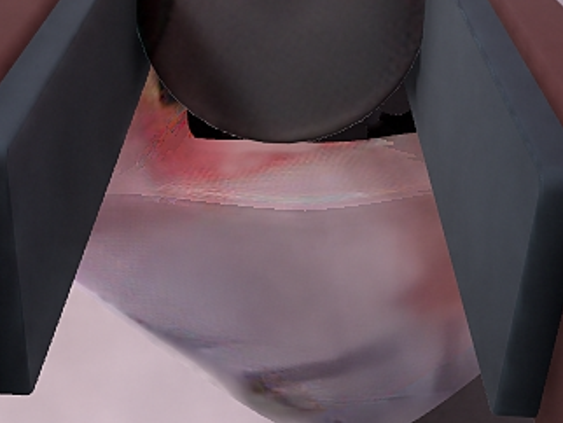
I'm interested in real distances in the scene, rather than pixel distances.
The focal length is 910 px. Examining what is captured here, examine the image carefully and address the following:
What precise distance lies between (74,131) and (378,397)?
0.406 metres

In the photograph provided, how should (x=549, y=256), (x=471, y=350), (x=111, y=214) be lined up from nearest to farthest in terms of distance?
1. (x=549, y=256)
2. (x=111, y=214)
3. (x=471, y=350)

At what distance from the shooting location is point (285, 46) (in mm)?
101

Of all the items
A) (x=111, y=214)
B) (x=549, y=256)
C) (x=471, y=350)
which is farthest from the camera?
(x=471, y=350)

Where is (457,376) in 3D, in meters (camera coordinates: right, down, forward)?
(0.091, 0.085, 0.474)

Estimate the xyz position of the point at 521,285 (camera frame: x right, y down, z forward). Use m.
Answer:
(0.015, 0.005, 0.058)

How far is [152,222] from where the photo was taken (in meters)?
0.414

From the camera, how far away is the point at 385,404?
18.30 inches

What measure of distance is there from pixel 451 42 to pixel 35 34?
0.037m

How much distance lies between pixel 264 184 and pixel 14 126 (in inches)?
14.36

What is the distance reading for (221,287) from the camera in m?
0.425

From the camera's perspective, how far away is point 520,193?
0.059 m

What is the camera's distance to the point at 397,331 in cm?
43.6

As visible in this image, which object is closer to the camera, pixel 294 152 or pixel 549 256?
pixel 549 256

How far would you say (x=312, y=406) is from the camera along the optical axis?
0.462 meters

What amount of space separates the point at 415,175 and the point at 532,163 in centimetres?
36.1

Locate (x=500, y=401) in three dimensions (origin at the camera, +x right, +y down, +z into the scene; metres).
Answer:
(0.015, 0.013, 0.063)

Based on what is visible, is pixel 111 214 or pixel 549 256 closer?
pixel 549 256

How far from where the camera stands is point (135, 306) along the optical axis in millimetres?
470

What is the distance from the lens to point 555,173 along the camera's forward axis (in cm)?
5.4

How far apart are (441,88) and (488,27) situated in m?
0.012

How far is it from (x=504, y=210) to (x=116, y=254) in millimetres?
385
